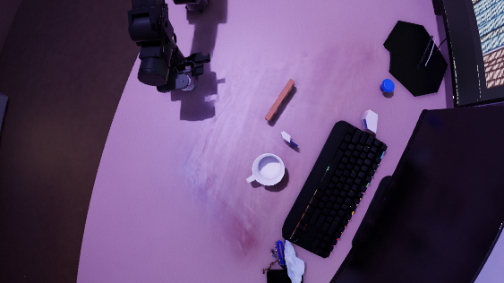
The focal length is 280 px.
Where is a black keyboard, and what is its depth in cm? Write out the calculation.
Position in the image: (324, 205)
Edges: (303, 248), (363, 131)
Size in the image = √((363 − 303)² + (248 − 131)²) = 131 px
True size ≈ 35.5 cm
Distance from the camera = focal length × true size / size in the image = 280 × 35.5 / 131 = 75.9 cm
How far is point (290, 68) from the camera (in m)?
0.718
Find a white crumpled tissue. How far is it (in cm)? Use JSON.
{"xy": [296, 270], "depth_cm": 73.6}
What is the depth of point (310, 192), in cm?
73.8
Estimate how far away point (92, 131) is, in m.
1.564
